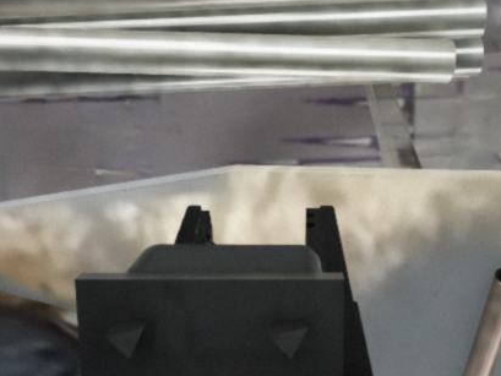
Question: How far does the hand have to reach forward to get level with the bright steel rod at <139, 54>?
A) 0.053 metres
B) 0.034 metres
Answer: A

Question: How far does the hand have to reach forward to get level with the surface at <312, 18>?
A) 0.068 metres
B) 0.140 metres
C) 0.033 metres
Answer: A

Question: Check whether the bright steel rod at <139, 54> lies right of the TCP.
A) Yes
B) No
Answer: B

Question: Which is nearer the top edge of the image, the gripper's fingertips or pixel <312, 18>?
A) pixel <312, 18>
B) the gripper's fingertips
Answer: A

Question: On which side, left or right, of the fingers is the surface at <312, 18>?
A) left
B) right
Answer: B

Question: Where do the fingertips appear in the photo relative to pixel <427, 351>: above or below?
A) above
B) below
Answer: A

